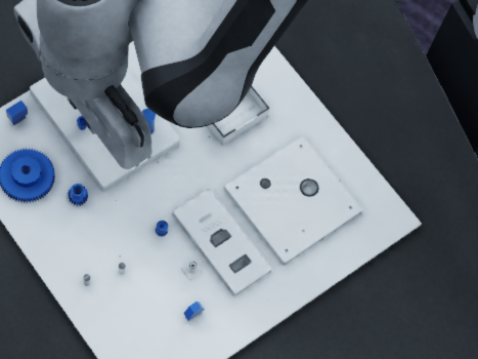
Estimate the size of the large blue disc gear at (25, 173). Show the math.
Real size ~ 6.3 cm
Edges: (7, 155), (45, 194)
Apparent size = sqrt((45 - 7)**2 + (194 - 155)**2) = 54 px
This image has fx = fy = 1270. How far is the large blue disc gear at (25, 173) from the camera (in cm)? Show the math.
Depth = focal length * real size / apparent size = 1270 * 6.3 / 54 = 148.2 cm
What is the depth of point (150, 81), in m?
1.156
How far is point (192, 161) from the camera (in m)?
1.439
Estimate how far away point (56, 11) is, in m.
1.140
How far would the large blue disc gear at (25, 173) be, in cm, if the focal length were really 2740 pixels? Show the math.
Depth = focal length * real size / apparent size = 2740 * 6.3 / 54 = 319.7 cm
